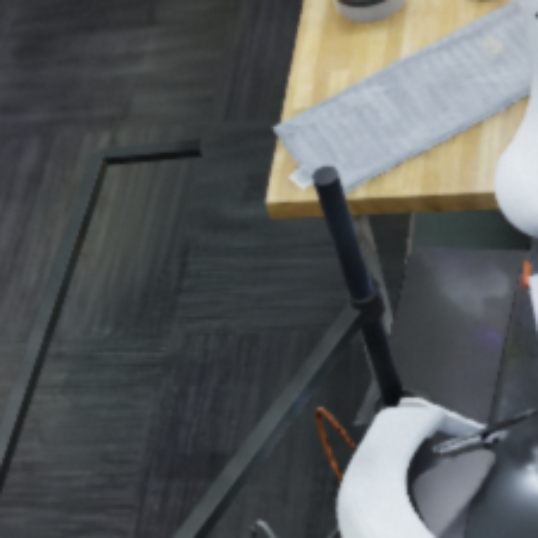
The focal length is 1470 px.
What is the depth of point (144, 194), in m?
3.35
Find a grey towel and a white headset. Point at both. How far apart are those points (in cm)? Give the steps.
Grey towel: pixel (453, 70), depth ≈ 224.5 cm
White headset: pixel (379, 501), depth ≈ 170.9 cm
Offset in the image plane ≈ 64.3 cm
Depth offset = 224.5 − 170.9 = 53.6 cm
Straight-line distance = √(offset in the image plane² + depth offset²) = √(64.3² + 53.6²) = 83.7 cm
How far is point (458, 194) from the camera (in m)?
2.11
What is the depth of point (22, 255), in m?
3.35
